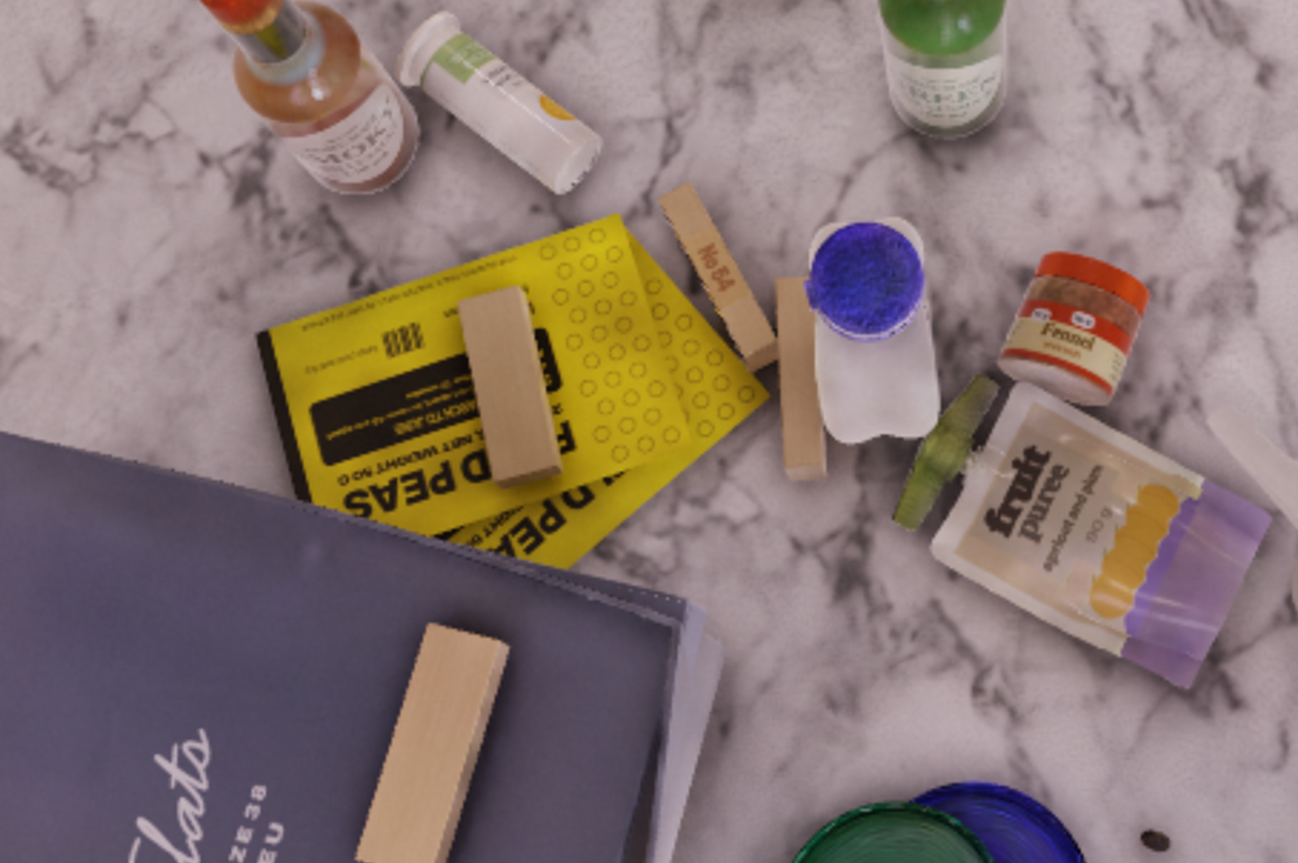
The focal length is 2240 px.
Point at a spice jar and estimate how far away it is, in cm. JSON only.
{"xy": [1087, 327], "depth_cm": 84.5}
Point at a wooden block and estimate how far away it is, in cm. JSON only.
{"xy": [516, 378], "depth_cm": 87.6}
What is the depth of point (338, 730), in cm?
73.5
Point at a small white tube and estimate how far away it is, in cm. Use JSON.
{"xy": [487, 112], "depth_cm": 90.7}
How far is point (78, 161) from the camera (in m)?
0.941
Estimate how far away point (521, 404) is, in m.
0.872
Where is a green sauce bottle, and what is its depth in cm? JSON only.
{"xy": [916, 10], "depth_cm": 82.8}
